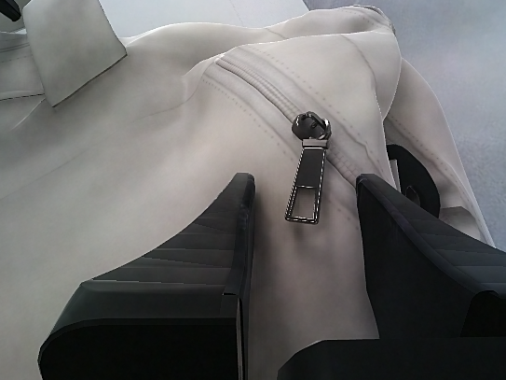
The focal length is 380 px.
Q1. How far is pixel (316, 74) laterally from where the fingertips are?
A1. 5 mm right

Q2. How much farther forward along the gripper's pointing direction is pixel (316, 74) than the fingertips?
A: 31 mm B: 18 mm
A2. A

Q3. To aim straight at pixel (316, 74), how far up or down in the gripper's frame should the gripper travel?
A: 31 mm down B: 31 mm up
A3. B

